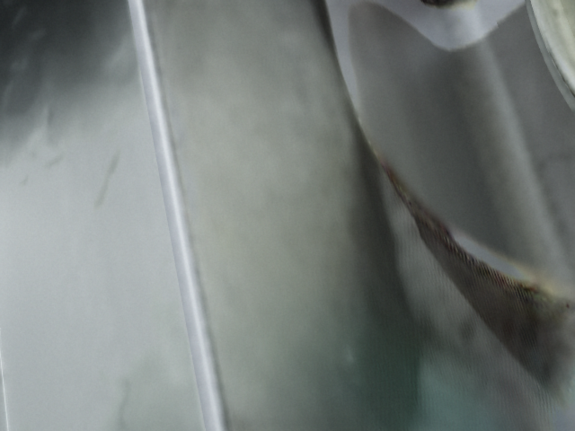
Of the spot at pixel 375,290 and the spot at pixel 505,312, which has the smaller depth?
Looks like the spot at pixel 375,290.
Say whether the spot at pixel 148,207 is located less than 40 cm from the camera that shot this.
Yes.
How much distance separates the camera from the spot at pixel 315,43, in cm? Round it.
It's about 44 cm away.
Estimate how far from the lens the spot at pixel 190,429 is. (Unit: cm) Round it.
28 cm from the camera.
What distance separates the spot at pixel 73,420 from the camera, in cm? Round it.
It's 31 cm away.
